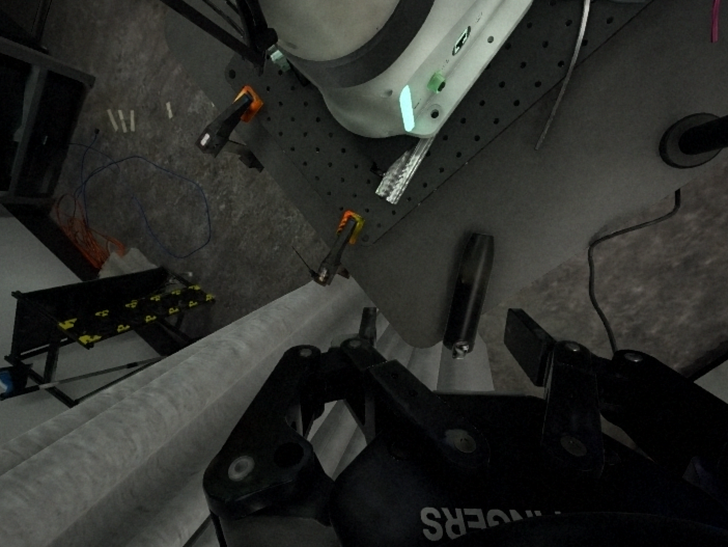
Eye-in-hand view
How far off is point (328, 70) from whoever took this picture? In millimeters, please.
Maybe 208 mm.
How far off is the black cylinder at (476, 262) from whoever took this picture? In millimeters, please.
Maybe 338 mm.
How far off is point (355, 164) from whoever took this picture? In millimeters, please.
Maybe 382 mm.
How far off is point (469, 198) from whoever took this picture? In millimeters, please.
Maybe 363 mm.
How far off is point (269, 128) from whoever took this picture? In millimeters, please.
Maybe 405 mm.
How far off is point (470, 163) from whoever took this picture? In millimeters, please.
Maybe 356 mm.
